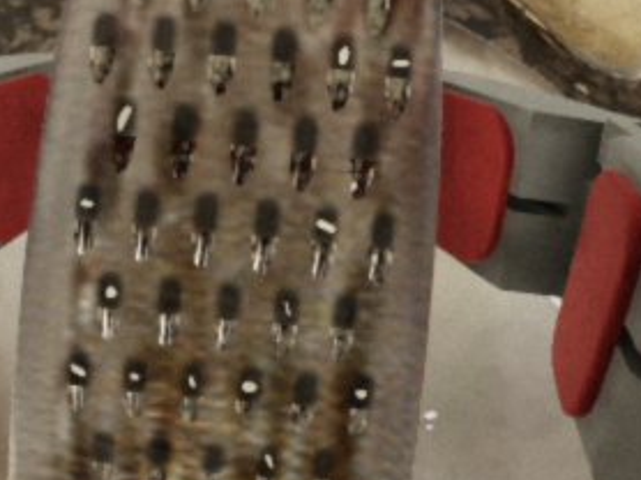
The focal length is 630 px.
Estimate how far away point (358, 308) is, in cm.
11.2
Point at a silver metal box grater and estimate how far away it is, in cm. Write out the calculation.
Location: (317, 54)
Endpoints: (25, 248), (432, 285)
Size in pixels = sqrt((432 - 25)^2 + (285 - 248)^2) = 409 px
Actual size ≈ 7.3 cm
Distance = focal length * actual size / size in pixels = 630 * 7.3 / 409 = 11.2 cm
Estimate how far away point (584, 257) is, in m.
0.077
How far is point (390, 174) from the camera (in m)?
0.109
